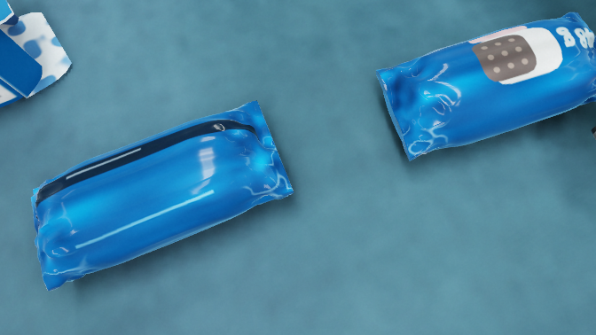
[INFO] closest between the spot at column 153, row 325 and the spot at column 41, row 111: the spot at column 153, row 325
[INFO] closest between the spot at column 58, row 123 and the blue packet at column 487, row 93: the blue packet at column 487, row 93
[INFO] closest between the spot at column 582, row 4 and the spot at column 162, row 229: the spot at column 162, row 229
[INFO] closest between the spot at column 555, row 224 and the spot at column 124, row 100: the spot at column 555, row 224
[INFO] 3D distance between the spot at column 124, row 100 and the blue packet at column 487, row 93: 17 cm
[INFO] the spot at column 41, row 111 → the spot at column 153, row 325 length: 12 cm
